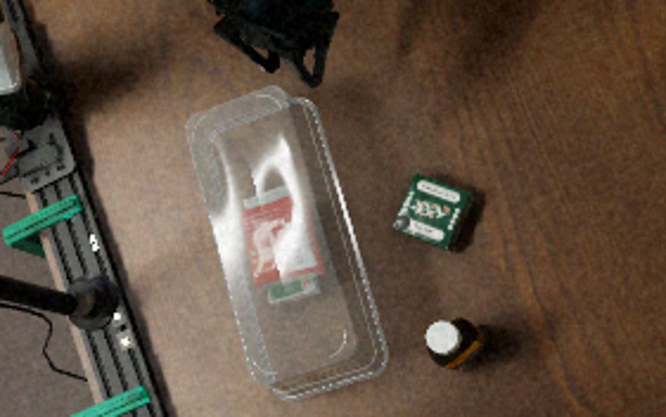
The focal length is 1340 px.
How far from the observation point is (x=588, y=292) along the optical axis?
135.6cm

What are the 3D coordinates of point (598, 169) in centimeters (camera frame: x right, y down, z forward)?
(26.4, -3.9, 137.6)

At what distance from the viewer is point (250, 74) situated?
1.49 metres

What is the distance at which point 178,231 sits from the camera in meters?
1.48

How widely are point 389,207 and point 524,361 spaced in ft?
0.70

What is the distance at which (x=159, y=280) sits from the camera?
4.833 ft

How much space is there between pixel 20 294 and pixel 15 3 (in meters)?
0.41

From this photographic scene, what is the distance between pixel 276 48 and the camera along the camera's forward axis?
123.2 cm

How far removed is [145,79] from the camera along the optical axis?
1.52 metres

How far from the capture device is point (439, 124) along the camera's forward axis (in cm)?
142.6

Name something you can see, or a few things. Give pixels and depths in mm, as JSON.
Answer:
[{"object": "dark green small box", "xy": [427, 221], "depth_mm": 1383}, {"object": "clear plastic container", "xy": [261, 155], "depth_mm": 1363}]

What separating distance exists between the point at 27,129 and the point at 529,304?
1.955 feet

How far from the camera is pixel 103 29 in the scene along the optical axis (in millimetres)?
1548

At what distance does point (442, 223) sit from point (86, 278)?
398mm

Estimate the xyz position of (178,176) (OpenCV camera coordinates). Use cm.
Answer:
(-17.3, -3.6, 149.0)
